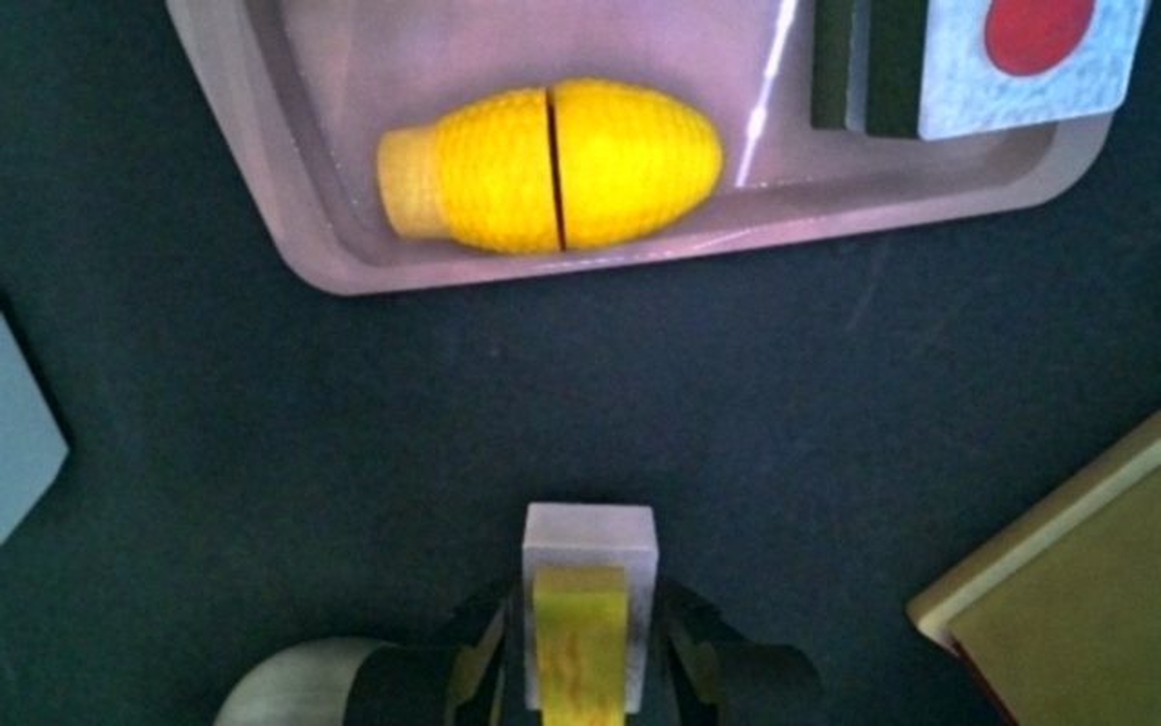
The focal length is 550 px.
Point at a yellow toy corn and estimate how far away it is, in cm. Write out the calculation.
Pixel: (494, 169)
Endpoints: (463, 107), (474, 246)
Size in pixels = sqrt((474 - 463)^2 + (246 - 107)^2) = 139 px
Physical size ≈ 3.0 cm
Depth = focal length * physical size / size in pixels = 550 * 3.0 / 139 = 11.9 cm
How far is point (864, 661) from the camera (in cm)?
23.0
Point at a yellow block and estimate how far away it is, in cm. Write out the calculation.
Pixel: (575, 659)
Endpoints: (536, 645), (625, 645)
Size in pixels = 625 - 536 = 89 px
Physical size ≈ 2.5 cm
Depth = focal length * physical size / size in pixels = 550 * 2.5 / 89 = 15.4 cm
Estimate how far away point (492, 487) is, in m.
0.19
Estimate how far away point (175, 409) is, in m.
0.18
